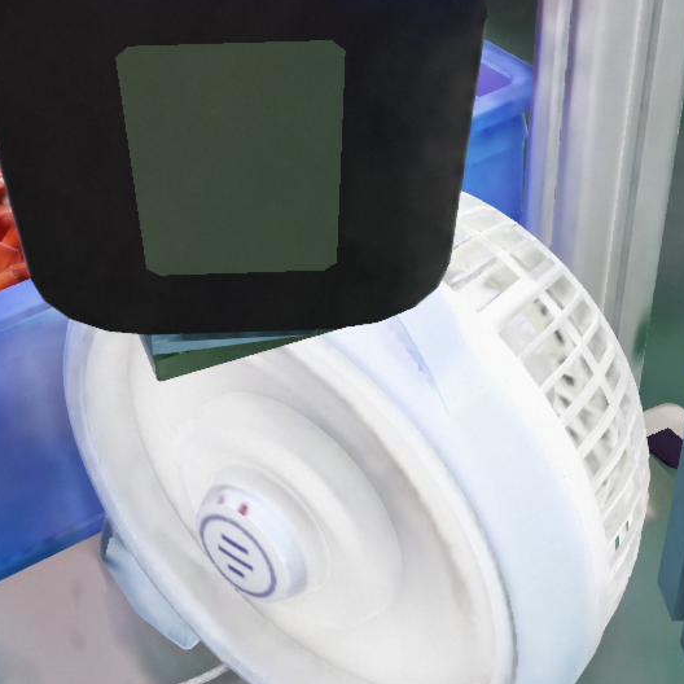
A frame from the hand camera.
Query: How far back from the lens is the black rounded slab located at (223, 192)? Give it in m. Tell me briefly.
Result: About 0.105 m from the camera.
Query: So how far away from us is the surface at (376, 34) in this picture? Give it in m. Tell me briefly.
Result: Around 0.093 m.
Query: Quick sanity check: the surface at (99, 176) more than 0.2 m out from the camera?
Result: no
Query: Determine the distance from the black rounded slab located at (223, 192) to the surface at (376, 34). Give it in m. Tell me briefly.
Result: approx 0.019 m
